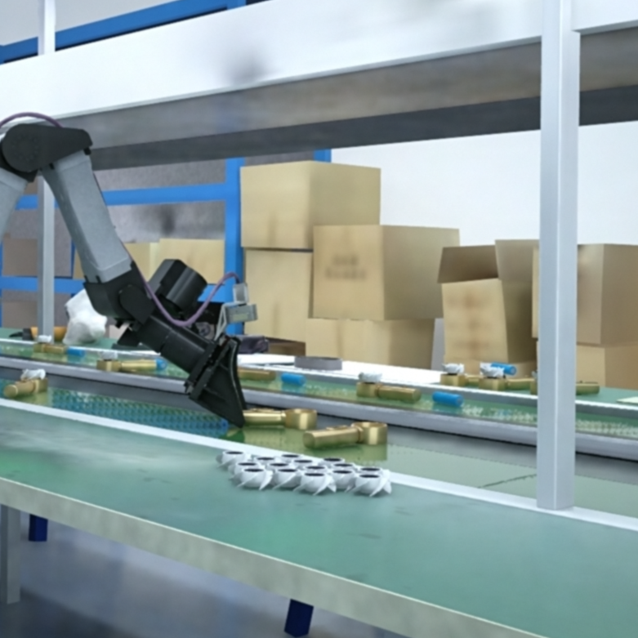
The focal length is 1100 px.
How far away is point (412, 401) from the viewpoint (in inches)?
75.13

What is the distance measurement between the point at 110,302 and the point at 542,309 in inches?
26.69

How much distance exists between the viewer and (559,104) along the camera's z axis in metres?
1.02

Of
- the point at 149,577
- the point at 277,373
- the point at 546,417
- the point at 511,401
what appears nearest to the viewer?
the point at 546,417

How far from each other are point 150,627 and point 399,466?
71.19 inches

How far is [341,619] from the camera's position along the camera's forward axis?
118.34 inches

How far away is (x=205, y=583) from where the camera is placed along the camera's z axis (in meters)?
3.31

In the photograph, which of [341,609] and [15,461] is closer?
[341,609]

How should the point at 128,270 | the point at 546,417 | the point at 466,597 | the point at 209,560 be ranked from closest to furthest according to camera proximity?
1. the point at 466,597
2. the point at 209,560
3. the point at 546,417
4. the point at 128,270

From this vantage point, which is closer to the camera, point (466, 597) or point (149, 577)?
point (466, 597)

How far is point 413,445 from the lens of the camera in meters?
1.44

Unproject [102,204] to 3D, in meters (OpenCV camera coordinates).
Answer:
(-0.297, -0.157, 1.497)

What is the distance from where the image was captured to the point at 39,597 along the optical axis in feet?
10.27

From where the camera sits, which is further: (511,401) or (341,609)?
(511,401)

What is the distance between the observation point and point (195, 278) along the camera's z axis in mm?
1587

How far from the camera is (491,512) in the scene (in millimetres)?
1036

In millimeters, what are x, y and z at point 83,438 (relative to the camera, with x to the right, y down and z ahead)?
(-303, 154, 1414)

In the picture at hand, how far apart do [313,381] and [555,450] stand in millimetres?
1198

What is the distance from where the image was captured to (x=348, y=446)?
1.43 m

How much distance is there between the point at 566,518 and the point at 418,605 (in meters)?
0.30

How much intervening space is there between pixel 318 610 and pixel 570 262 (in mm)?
2223

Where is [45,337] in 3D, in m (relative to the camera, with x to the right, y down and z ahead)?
(-0.693, 0.048, 2.771)

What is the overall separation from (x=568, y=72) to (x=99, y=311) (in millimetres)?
785
